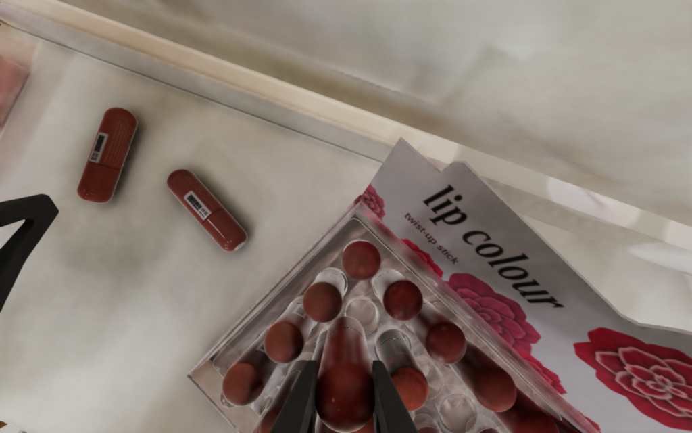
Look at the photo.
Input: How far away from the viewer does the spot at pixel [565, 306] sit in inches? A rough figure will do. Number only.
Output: 4
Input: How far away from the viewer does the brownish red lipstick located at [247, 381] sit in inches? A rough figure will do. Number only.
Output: 6
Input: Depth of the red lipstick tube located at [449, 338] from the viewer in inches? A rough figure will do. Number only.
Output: 5
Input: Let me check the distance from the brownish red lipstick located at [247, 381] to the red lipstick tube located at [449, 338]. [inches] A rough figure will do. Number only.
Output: 4
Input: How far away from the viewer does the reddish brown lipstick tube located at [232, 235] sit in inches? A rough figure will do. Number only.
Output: 8
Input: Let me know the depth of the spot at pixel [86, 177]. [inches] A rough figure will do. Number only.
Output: 8
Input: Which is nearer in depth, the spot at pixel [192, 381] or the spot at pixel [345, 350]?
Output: spot at pixel [345, 350]
